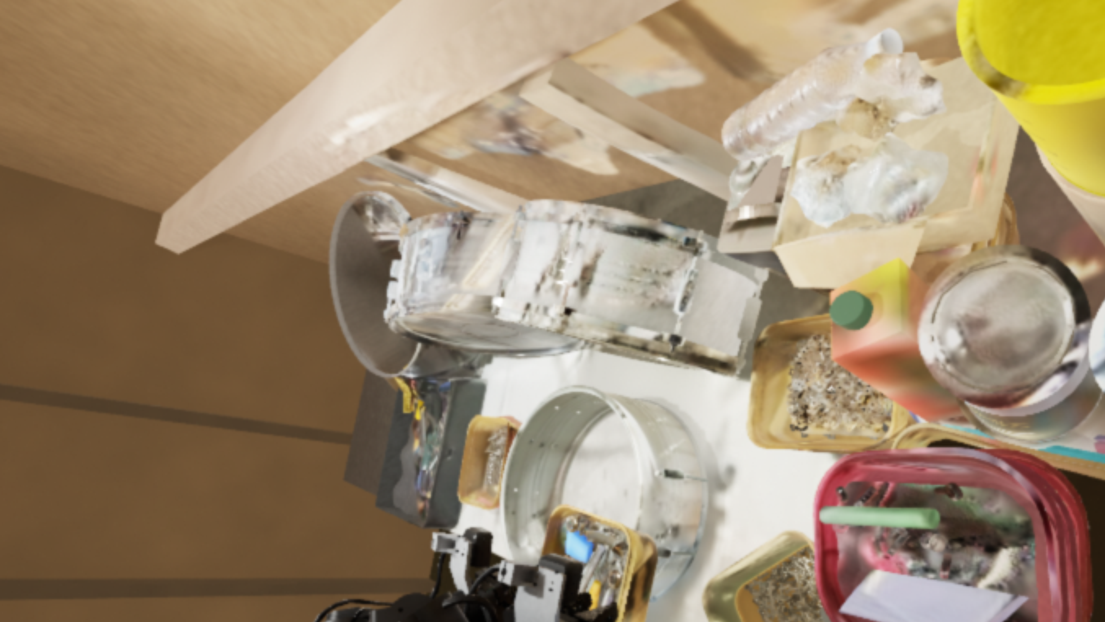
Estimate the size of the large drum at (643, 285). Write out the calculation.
Real size ≈ 33.6 cm
Edge pixels: (504, 249), (757, 315)
Size in the image = √((757 - 504)² + (315 - 249)²) = 261 px
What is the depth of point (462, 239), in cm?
105.5
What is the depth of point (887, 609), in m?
0.42
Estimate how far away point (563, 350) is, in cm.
130.9
